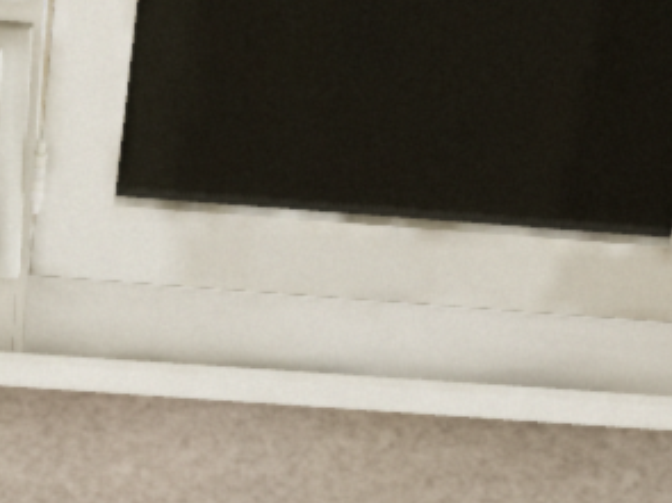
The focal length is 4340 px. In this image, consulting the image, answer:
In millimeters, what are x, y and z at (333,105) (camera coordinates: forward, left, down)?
(2933, 2, -98)

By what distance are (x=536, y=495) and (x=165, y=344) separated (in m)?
0.288

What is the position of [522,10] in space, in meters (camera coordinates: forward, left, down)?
(2.856, -0.123, -0.159)

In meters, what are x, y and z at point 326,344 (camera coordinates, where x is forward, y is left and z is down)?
(3.129, 0.007, 0.067)

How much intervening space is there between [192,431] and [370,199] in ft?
0.772

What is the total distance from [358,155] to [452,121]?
73mm

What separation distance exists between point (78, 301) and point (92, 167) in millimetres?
153

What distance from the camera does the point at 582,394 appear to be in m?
3.146

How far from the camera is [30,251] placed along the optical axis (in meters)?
3.071

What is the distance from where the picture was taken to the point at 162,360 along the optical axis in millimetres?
3145

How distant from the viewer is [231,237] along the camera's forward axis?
119.33 inches

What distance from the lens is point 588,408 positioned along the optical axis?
3146 millimetres

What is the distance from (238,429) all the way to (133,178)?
23.1 centimetres

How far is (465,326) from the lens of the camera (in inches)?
122.49

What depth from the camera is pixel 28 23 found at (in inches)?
112.02

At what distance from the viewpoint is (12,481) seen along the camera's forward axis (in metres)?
3.078

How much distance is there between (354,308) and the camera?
309.5 cm
